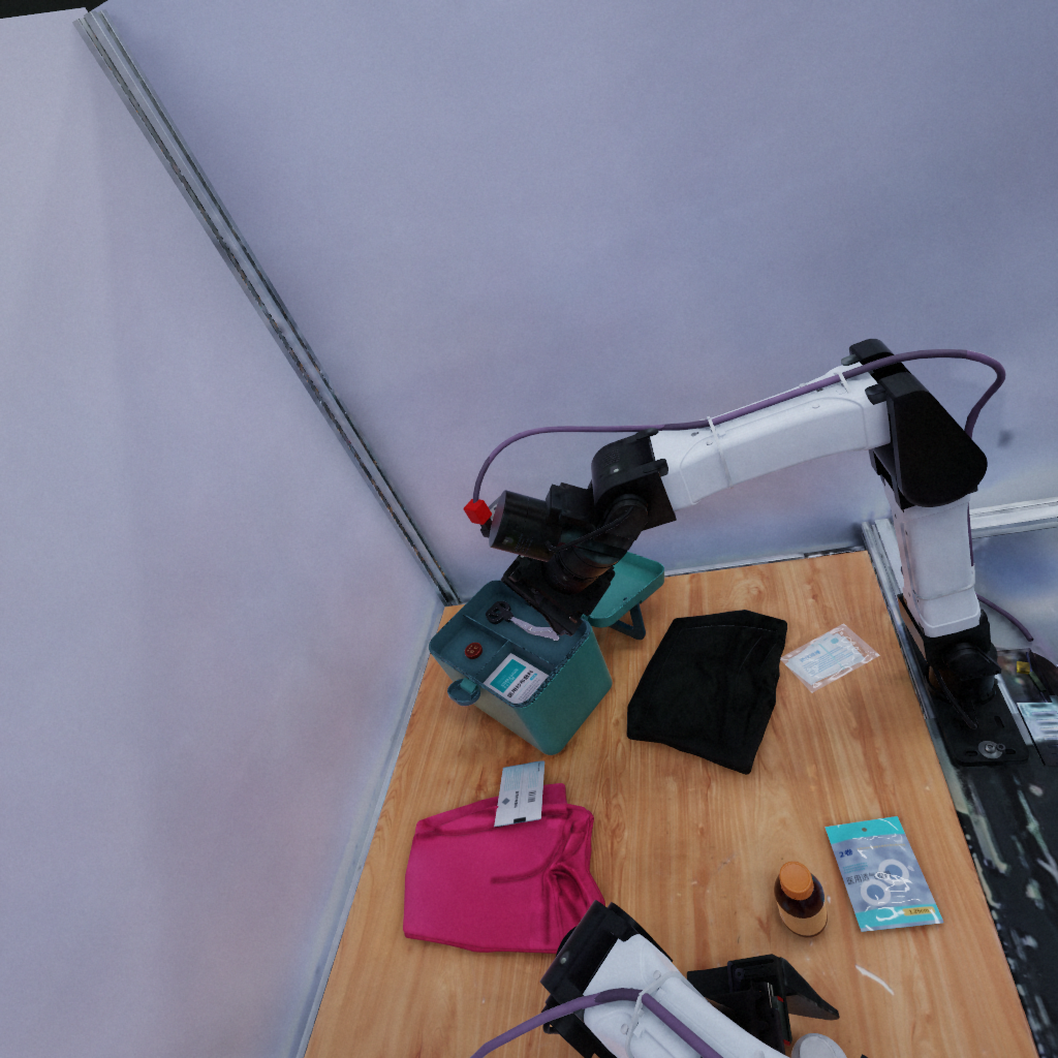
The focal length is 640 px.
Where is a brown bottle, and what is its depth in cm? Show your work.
Location: (792, 912)
Edges: (779, 908), (824, 901)
Apparent size = sqrt((824 - 779)^2 + (908 - 901)^2) = 46 px
Real size ≈ 4.2 cm
Depth = focal length * real size / apparent size = 640 * 4.2 / 46 = 58.4 cm
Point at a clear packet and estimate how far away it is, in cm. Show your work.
Location: (816, 661)
Edges: (795, 675), (861, 639)
Apparent size = sqrt((861 - 795)^2 + (675 - 639)^2) = 75 px
Real size ≈ 10.1 cm
Depth = focal length * real size / apparent size = 640 * 10.1 / 75 = 86.2 cm
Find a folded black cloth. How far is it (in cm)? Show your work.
Location: (723, 706)
Edges: (649, 661), (775, 700)
Apparent size = sqrt((775 - 649)^2 + (700 - 661)^2) = 132 px
Real size ≈ 17.6 cm
Depth = focal length * real size / apparent size = 640 * 17.6 / 132 = 85.3 cm
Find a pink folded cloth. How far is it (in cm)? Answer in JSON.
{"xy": [478, 901], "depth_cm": 75.2}
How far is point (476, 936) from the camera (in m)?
0.728
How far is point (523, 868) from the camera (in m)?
0.763
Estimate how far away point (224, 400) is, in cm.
80.6
